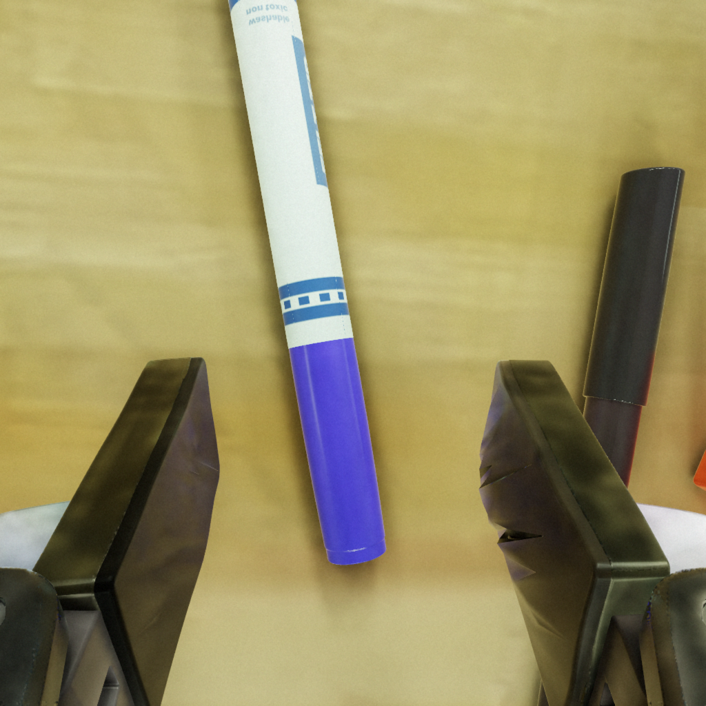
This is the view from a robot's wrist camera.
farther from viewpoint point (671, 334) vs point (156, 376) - Point (671, 334).
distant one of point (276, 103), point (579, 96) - Point (579, 96).
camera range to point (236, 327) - 5.4 inches.
